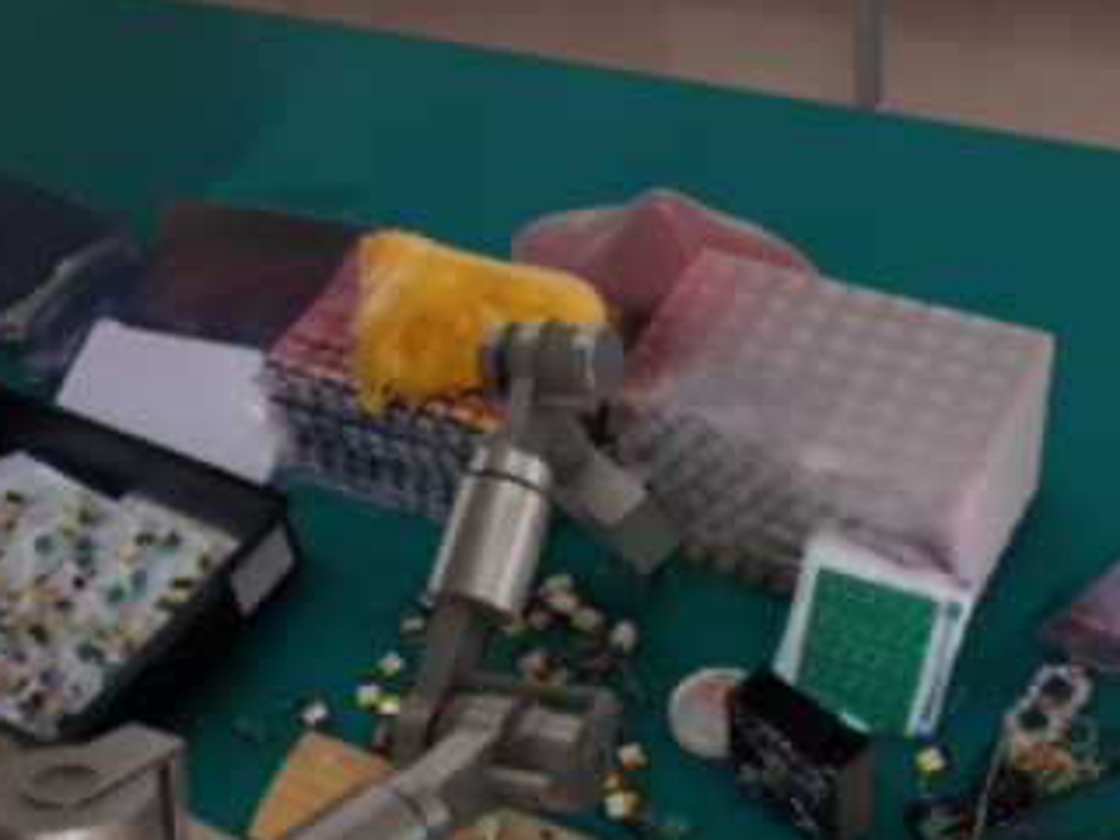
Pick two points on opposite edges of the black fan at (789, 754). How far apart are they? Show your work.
Physical size ~ 14.2 cm
Edge pixels: (724, 709), (870, 810)
Size in the image = sqrt((870 - 724)**2 + (810 - 709)**2) = 178 px
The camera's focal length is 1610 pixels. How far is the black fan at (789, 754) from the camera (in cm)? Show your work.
Depth = focal length * physical size / size in the image = 1610 * 14.2 / 178 = 128.4 cm
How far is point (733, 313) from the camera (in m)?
1.493
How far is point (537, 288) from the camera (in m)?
1.567
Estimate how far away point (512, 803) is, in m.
1.110
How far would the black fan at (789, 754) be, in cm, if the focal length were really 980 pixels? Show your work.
Depth = focal length * physical size / size in the image = 980 * 14.2 / 178 = 78.2 cm
